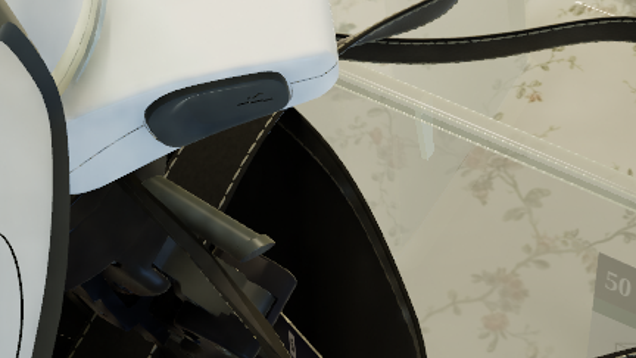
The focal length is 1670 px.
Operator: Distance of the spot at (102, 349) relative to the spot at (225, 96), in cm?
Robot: Around 20.3 centimeters.
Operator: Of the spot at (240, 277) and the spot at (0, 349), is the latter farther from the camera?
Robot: No.
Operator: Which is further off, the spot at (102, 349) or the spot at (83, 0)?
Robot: Farther: the spot at (102, 349)
